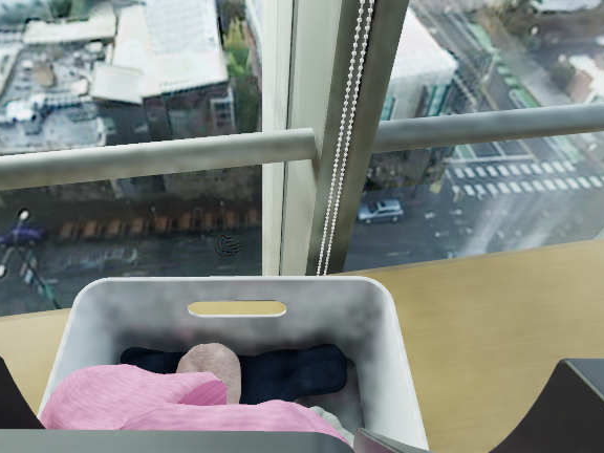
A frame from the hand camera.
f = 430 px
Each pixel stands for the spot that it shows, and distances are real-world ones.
the spot at pixel (346, 167) to the spot at pixel (122, 319) straight line = 30.2 cm
the spot at pixel (201, 427) to the spot at pixel (131, 327) straight line = 38.1 cm
the spot at pixel (523, 117) to the spot at pixel (111, 403) straight line = 57.6 cm
measured depth of the spot at pixel (122, 319) = 44.1 cm
camera range to the spot at pixel (111, 403) = 14.0 cm
